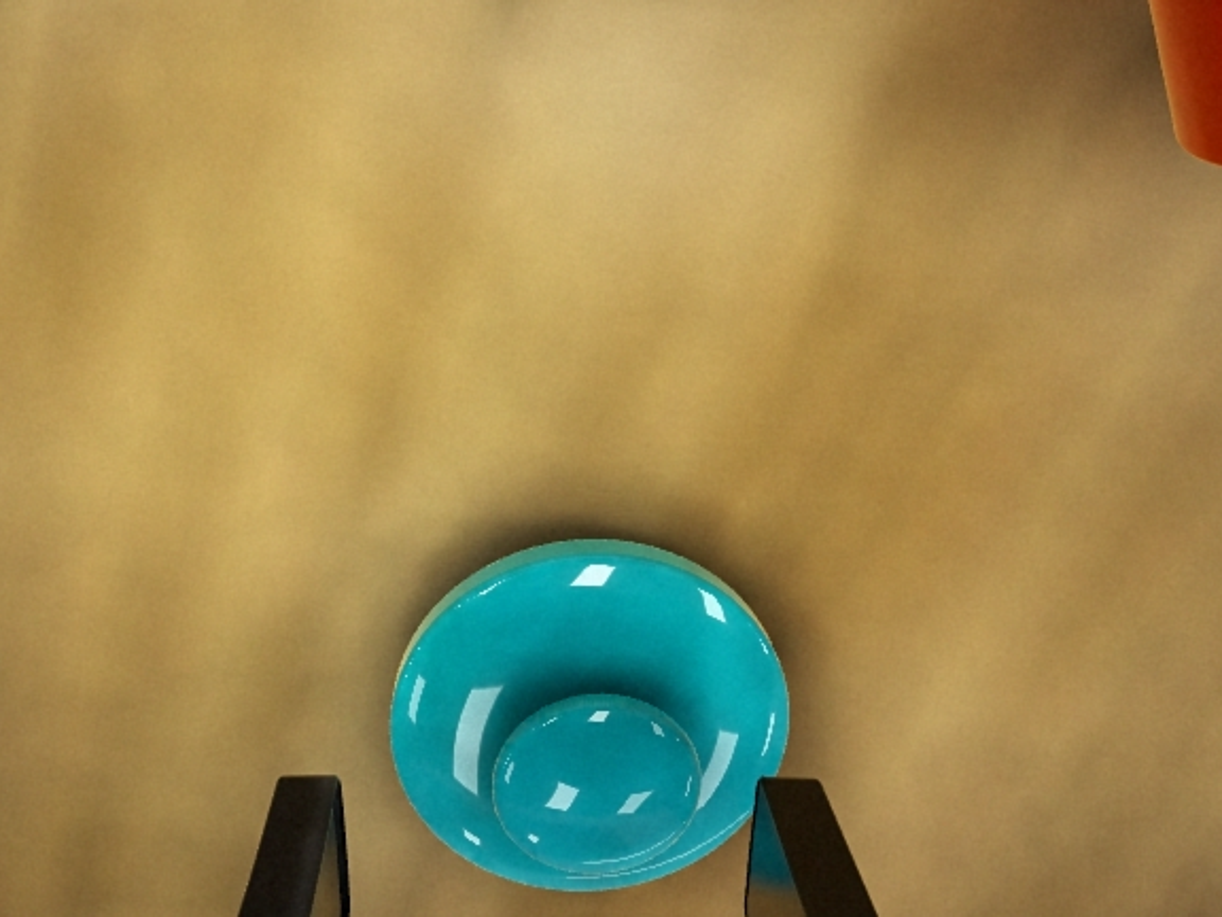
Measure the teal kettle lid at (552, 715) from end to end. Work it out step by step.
Physical size ≈ 5.5 cm
Opposite edges: (390, 715), (789, 715)
Apparent size = 789 - 390 = 399 px
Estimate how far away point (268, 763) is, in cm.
15.6
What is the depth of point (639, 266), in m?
0.13
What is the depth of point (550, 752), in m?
0.13
